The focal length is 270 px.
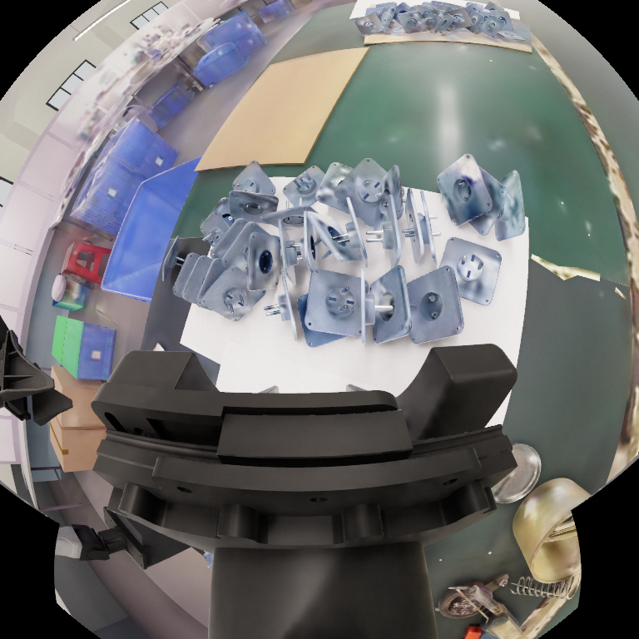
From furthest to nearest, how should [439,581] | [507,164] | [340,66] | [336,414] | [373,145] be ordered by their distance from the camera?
[340,66] > [373,145] > [507,164] > [439,581] > [336,414]

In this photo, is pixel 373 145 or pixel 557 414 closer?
pixel 557 414

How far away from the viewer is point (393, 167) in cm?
24.3

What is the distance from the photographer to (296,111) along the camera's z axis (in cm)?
40.4

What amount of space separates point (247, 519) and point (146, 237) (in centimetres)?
118.4

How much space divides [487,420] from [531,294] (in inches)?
9.76

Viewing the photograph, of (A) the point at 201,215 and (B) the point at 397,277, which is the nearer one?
(B) the point at 397,277

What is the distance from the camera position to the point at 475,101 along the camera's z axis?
0.28 metres

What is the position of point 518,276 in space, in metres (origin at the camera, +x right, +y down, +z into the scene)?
(0.212, -0.046, 0.227)

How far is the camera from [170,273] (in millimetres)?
439

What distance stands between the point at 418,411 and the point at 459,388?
0.02m

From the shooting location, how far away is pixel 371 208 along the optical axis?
11.37 inches

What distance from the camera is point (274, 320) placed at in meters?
0.33

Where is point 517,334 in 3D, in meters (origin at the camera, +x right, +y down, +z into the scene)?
(0.201, 0.015, 0.218)

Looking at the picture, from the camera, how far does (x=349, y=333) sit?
0.902 feet

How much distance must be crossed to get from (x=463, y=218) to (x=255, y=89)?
0.64 meters

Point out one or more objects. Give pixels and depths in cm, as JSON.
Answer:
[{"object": "square plate", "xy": [353, 233], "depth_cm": 25.2}, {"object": "tan cardboard sheet", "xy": [278, 104], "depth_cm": 43.4}]

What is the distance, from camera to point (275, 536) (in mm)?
34
